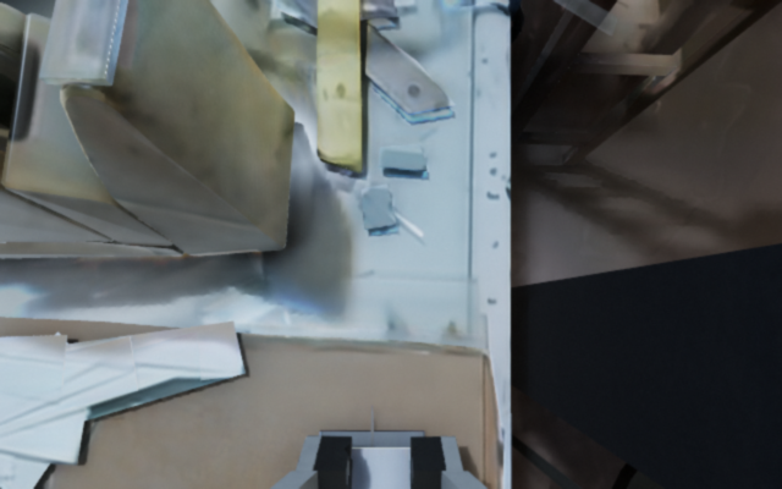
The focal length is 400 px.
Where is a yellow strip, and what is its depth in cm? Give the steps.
Position in the image: (343, 60)
Edges: (316, 86), (361, 86)
Size in pixels = 361 - 316 = 45 px
True size ≈ 1.9 cm
Depth = focal length × true size / size in pixels = 400 × 1.9 / 45 = 16.9 cm
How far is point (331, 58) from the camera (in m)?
0.17
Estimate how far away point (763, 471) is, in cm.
18.4
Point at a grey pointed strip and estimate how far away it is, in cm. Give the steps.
Position in the image: (412, 83)
Edges: (366, 44), (435, 109)
Size in pixels = √((435 - 366)² + (109 - 44)²) = 95 px
True size ≈ 4.3 cm
Depth = focal length × true size / size in pixels = 400 × 4.3 / 95 = 18.1 cm
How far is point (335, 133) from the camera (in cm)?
17.2
